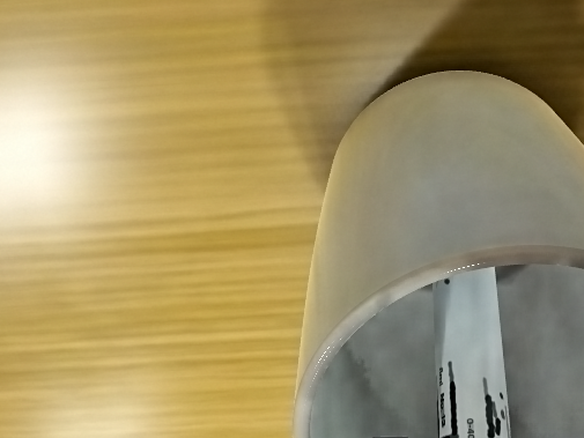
Question: Judge whether pixel 490,23 lies more than 40 cm away from the camera.
Answer: nope

Question: Check whether the distance from the camera to the whiteboard marker at 458,362 is below 10 cm.
Answer: nope

Question: Based on this photo, what's the distance between pixel 37,216 and the whiteboard marker at 458,362? Answer in a sentence.
Answer: Pixel 37,216 and the whiteboard marker at 458,362 sit about 15.7 cm from each other.

Question: Of pixel 135,0 and pixel 563,179, which has the smaller depth? Answer in a sentence.
Answer: Comparing pixel 135,0 and pixel 563,179, the smaller distance from the camera belongs to pixel 563,179.

Question: the depth at pixel 227,108? Answer in a sentence.
Answer: From the look of it, pixel 227,108 is 27.0 cm from the camera.

Question: How far apart, point to point, are pixel 490,23 and pixel 563,179? Answer in a sentence.
Answer: Measured point to point, pixel 490,23 and pixel 563,179 are 9.0 cm apart.

Question: How far is pixel 135,0 from pixel 272,230? Answer in a sentence.
Answer: In the real scene, pixel 135,0 and pixel 272,230 are separated by 8.5 cm, point to point.

Question: Tell me how far into the scene pixel 37,216 sits, measured from the camera. Answer in a sentence.
Answer: Seen from the camera, pixel 37,216 lies at a depth of 29.2 cm.

